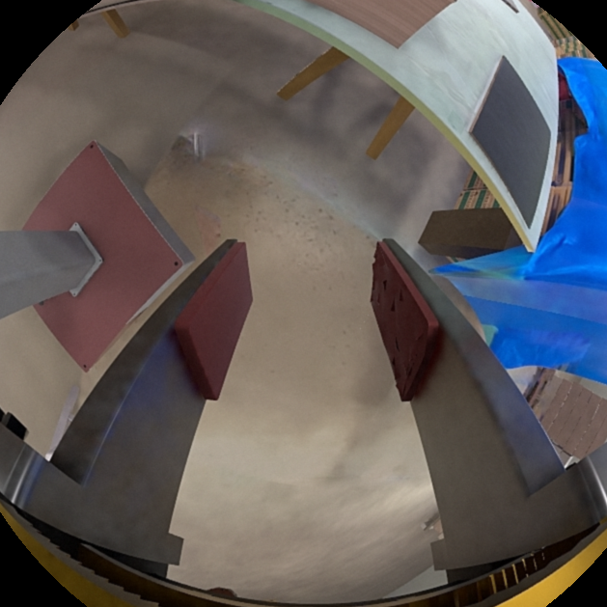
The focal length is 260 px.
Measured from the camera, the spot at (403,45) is 23.4 cm away.
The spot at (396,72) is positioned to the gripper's right.
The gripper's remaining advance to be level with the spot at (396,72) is 31.3 cm.
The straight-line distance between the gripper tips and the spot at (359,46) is 37.9 cm.
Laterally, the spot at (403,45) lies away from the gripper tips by 13.8 cm to the right.
